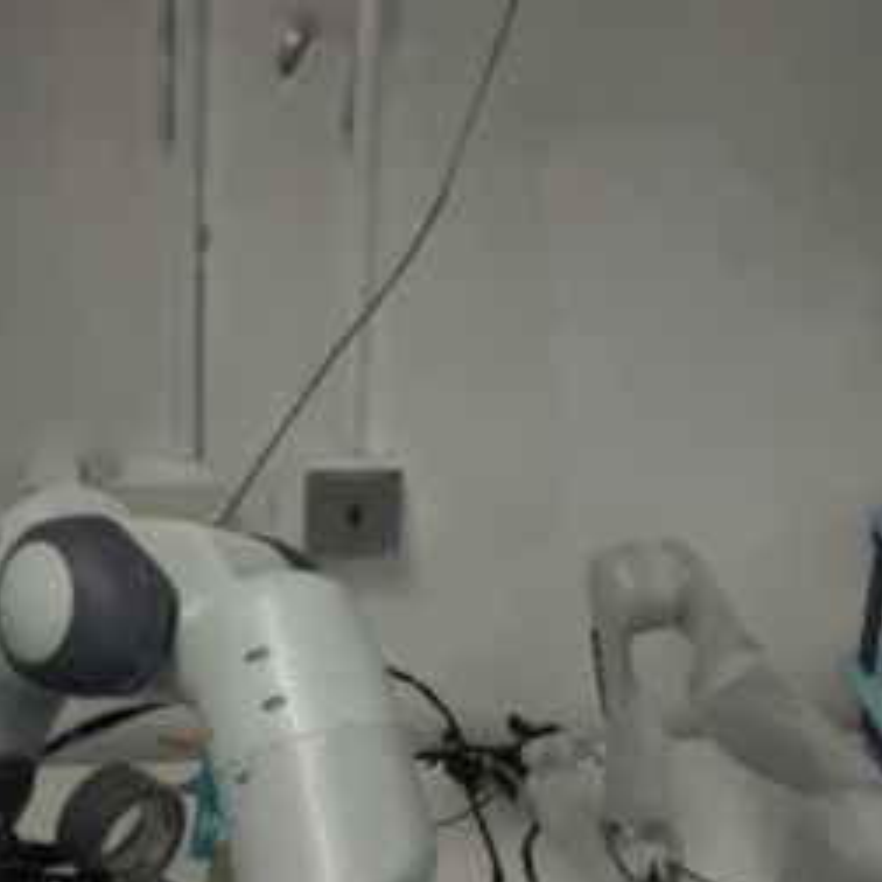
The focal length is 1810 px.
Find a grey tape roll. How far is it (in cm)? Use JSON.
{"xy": [155, 824], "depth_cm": 158.7}
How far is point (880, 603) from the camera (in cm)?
215.8
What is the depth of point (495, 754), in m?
2.061
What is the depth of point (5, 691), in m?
1.138
